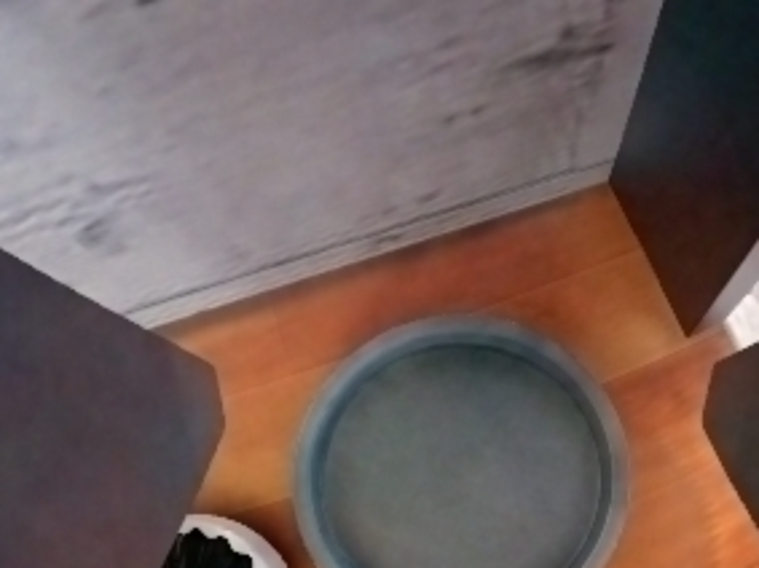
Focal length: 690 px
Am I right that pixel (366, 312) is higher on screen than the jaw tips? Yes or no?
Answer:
yes
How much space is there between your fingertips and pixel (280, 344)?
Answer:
approximately 3.4 inches
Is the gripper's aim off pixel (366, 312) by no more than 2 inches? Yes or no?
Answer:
yes
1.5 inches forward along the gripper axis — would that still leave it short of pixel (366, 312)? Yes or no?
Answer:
yes
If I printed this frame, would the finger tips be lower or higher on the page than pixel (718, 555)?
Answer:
higher
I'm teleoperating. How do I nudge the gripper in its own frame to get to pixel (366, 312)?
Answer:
left 0.9 inches, then down 1.0 inches, then forward 2.8 inches
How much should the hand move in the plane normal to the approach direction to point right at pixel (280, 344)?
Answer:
left 1.8 inches, then down 1.2 inches
